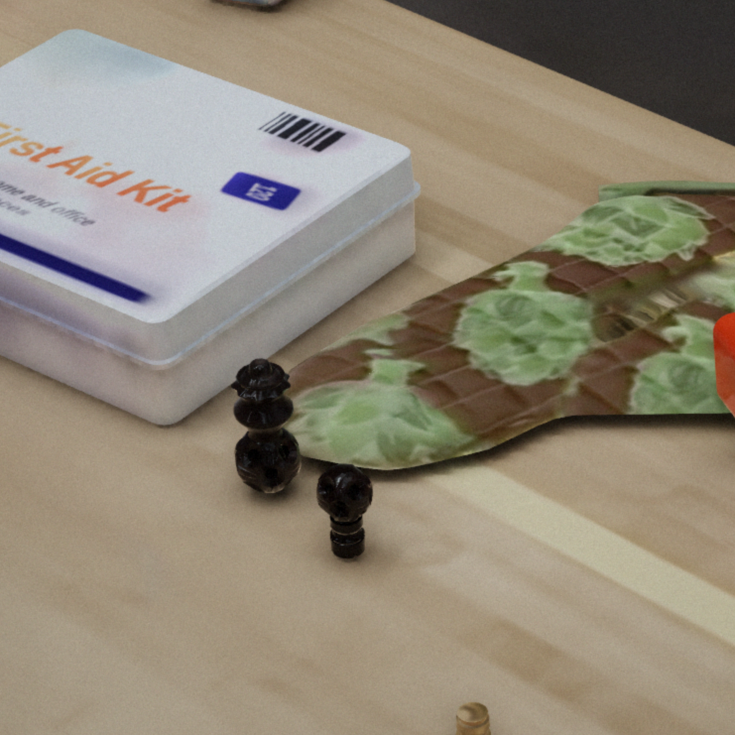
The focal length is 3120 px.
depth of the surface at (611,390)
I'd estimate 1.49 m.
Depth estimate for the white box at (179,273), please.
It's roughly 1.51 m from the lens.
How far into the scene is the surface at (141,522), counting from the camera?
Its depth is about 1.45 m.
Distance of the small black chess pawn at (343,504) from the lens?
I'd estimate 1.40 m.
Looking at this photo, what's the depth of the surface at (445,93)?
Roughly 1.77 m.
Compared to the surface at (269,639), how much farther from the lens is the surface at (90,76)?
Around 0.30 m, I think.
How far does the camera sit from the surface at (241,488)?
Looks like 1.47 m.
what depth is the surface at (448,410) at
The camera is 1.49 m from the surface at (448,410).
